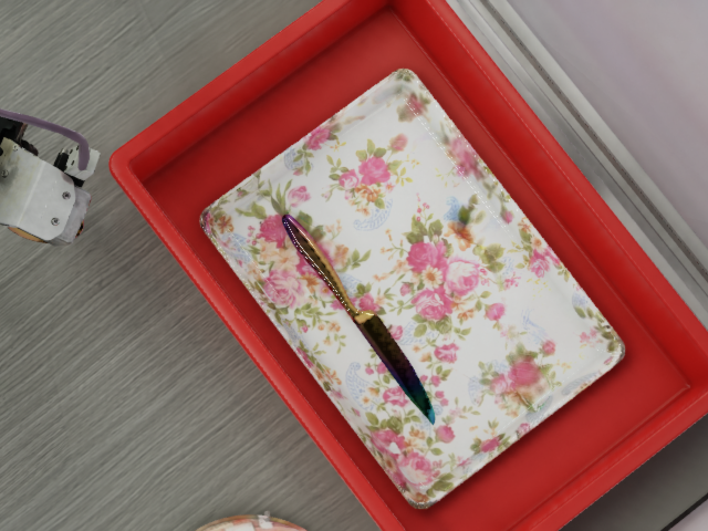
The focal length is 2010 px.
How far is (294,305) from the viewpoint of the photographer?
160.3 centimetres

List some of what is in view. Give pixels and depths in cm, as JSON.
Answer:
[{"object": "floral tray", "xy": [518, 298], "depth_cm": 161.4}, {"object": "iridescent knife", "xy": [393, 364], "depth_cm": 159.7}]

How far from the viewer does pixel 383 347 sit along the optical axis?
159.9cm

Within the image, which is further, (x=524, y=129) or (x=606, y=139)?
(x=606, y=139)

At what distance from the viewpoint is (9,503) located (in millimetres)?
1571

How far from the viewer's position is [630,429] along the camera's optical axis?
5.266 ft

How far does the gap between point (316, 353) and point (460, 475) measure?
0.15 metres

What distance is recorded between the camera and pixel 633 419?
1.61 meters

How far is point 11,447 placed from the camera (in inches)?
62.15

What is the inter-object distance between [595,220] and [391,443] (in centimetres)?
23.8

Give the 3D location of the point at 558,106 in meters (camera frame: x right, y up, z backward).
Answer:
(0.173, 0.134, -1.698)

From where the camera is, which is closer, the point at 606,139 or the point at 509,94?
the point at 509,94

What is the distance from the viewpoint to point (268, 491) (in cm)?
158.4

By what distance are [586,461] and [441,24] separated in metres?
0.36

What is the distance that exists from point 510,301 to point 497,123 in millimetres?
144

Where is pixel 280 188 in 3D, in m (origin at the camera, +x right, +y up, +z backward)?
(-0.059, 0.062, -1.618)

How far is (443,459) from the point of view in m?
1.59
